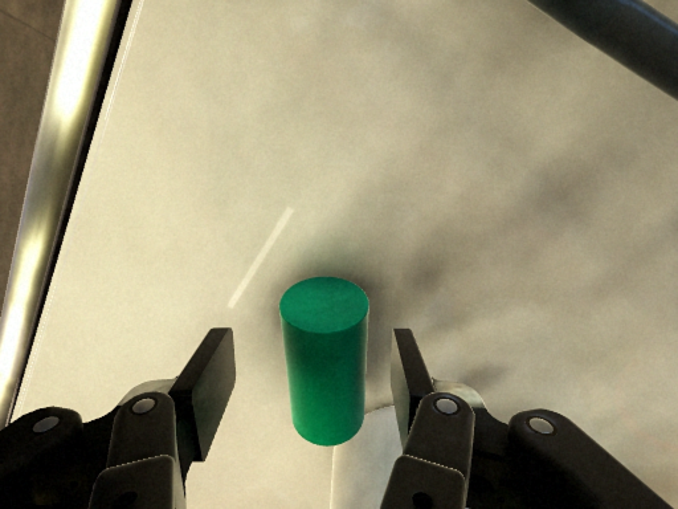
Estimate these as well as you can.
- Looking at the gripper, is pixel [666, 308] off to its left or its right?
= right
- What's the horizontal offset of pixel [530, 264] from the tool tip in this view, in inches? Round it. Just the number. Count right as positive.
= 3
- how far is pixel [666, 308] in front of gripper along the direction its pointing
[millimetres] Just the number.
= 17
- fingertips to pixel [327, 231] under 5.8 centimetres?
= yep
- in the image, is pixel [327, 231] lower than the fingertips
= nope
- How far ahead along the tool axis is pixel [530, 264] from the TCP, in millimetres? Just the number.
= 13
